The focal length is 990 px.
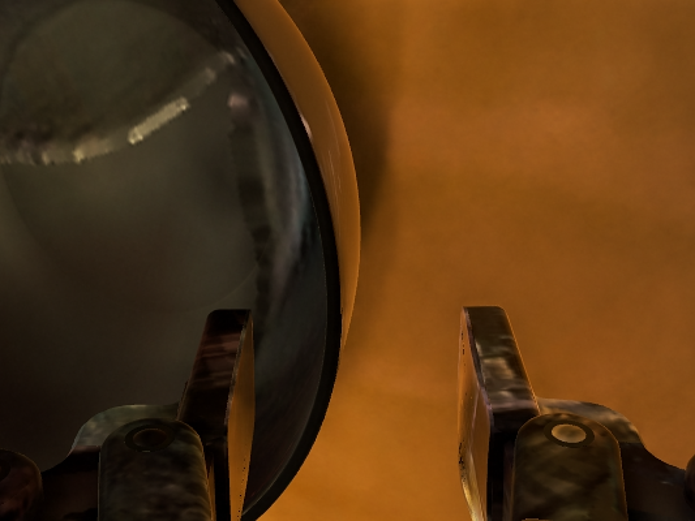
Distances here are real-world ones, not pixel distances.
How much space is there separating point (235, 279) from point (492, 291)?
0.069m

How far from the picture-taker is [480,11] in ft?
0.720

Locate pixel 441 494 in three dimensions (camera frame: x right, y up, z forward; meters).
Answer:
(0.026, -0.064, 0.271)

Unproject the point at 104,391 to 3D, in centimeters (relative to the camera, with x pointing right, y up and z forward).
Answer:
(-6.9, -3.7, 28.0)

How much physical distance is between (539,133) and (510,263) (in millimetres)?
33

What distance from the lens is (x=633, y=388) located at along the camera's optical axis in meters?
0.238

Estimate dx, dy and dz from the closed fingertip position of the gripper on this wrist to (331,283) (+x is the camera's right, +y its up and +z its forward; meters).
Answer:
(-0.004, 0.012, 0.020)

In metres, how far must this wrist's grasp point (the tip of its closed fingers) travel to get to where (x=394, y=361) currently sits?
0.101

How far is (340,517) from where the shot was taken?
11.30 inches

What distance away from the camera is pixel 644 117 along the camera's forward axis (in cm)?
21.4

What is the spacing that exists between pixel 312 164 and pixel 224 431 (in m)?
0.065

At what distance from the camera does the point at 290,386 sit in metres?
0.243

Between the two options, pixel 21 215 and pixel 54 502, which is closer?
pixel 54 502

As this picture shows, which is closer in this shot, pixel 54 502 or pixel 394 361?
pixel 54 502

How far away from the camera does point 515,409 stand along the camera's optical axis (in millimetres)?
125

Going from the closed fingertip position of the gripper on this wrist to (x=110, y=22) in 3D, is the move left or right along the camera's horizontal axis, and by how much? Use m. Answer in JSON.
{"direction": "left", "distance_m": 0.061}

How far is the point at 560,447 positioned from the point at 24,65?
0.667 ft

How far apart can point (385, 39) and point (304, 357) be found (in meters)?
0.078

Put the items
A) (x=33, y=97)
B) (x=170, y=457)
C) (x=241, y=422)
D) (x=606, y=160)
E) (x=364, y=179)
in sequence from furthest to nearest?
(x=33, y=97), (x=364, y=179), (x=606, y=160), (x=241, y=422), (x=170, y=457)

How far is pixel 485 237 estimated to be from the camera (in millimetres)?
238

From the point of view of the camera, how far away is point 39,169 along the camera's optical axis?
27.7 centimetres

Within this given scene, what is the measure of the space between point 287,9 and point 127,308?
0.327 ft

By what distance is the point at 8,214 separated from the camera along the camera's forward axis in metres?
0.285

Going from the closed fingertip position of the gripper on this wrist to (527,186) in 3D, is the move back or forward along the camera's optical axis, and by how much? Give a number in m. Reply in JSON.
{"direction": "forward", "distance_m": 0.069}

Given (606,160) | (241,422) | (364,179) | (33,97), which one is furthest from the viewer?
(33,97)

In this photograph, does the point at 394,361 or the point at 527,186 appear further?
the point at 394,361

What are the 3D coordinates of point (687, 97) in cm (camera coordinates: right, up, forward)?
(7.2, 3.4, 21.0)
